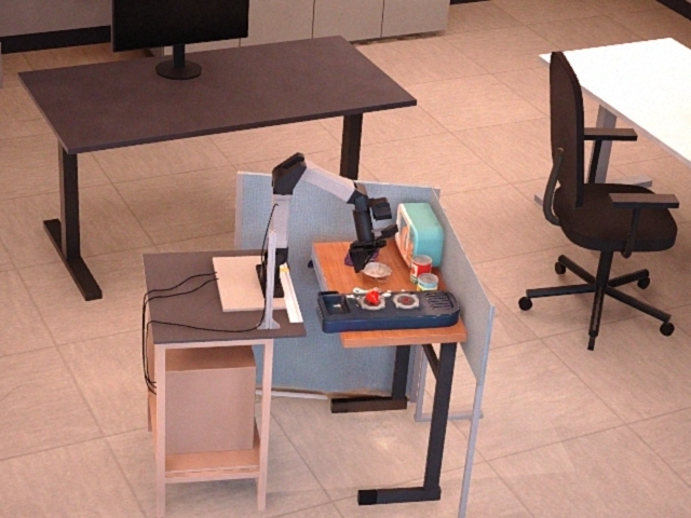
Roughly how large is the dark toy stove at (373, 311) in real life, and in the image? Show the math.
Physical size ~ 45.5 cm
Opposite edges: (316, 312), (459, 310)
Apparent size = sqrt((459 - 316)**2 + (312 - 310)**2) = 143 px
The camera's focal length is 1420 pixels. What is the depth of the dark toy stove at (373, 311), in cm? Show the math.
Distance from the camera = focal length * physical size / apparent size = 1420 * 45.5 / 143 = 451.8 cm
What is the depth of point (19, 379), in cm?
529.0
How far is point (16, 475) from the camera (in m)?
4.818
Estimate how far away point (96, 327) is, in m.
5.621
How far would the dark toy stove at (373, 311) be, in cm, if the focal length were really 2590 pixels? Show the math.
Distance from the camera = focal length * physical size / apparent size = 2590 * 45.5 / 143 = 824.1 cm
